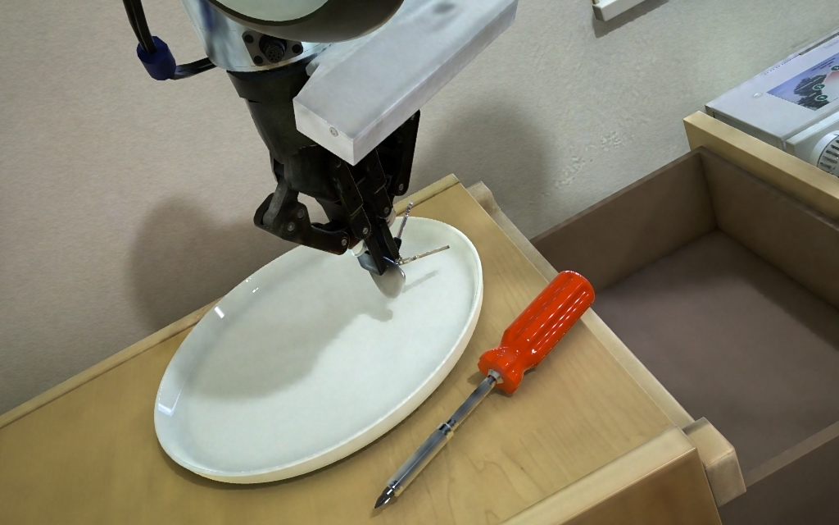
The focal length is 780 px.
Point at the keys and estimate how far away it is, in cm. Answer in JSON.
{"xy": [387, 280], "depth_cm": 53.8}
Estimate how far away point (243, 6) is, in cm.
25.6
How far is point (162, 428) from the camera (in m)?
0.557
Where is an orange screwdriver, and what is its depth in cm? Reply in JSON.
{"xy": [519, 350], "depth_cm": 46.1}
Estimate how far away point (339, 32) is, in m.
0.271
